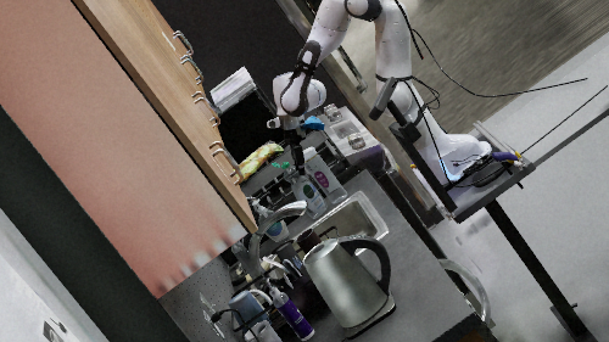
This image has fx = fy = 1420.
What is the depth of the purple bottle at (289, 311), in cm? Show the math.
Physical span: about 15.7 cm
Endpoints: (277, 296), (310, 338)
Apparent span = sqrt((310 - 277)^2 + (338 - 296)^2) = 53 px
Distance from the camera = focal length * physical span / apparent span = 1420 * 15.7 / 53 = 420.6 cm
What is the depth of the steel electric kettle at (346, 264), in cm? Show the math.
Physical span: about 24.2 cm
Endpoints: (327, 239), (381, 310)
Apparent span = sqrt((381 - 327)^2 + (310 - 239)^2) = 89 px
Distance from the camera = focal length * physical span / apparent span = 1420 * 24.2 / 89 = 386.1 cm
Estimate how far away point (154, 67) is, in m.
3.914
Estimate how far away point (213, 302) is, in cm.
428.5
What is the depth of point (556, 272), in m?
5.526
